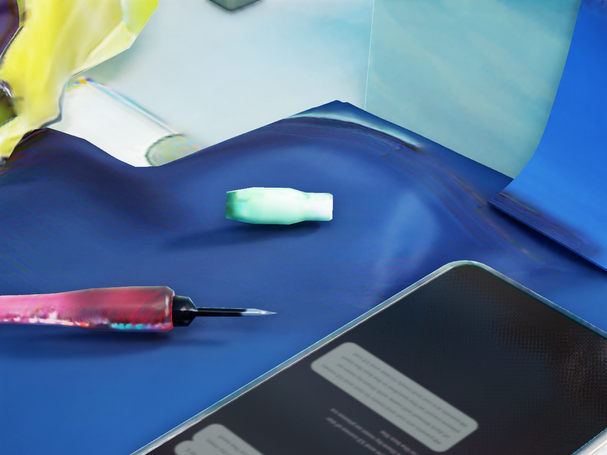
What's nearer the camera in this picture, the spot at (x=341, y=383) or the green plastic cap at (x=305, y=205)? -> spot at (x=341, y=383)
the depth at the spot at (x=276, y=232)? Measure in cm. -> 48.5
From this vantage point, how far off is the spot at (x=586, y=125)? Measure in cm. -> 49.5
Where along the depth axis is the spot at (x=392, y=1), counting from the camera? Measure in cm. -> 57.1
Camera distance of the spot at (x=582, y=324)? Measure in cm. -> 43.2
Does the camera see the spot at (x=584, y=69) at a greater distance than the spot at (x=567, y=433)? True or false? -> True.
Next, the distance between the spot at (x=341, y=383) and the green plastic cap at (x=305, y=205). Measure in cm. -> 8.2
